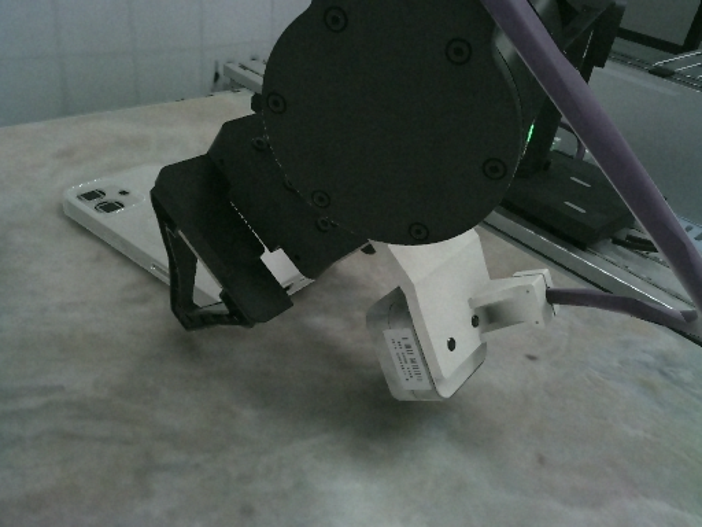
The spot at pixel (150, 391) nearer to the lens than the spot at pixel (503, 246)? Yes
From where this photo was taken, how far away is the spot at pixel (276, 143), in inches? 5.6 in
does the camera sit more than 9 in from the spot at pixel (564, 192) Yes
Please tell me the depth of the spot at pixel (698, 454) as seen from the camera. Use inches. 10.7 in
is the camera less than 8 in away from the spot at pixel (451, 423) No
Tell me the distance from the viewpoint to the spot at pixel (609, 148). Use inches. 4.1 in
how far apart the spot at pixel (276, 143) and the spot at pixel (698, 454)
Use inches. 9.4 in
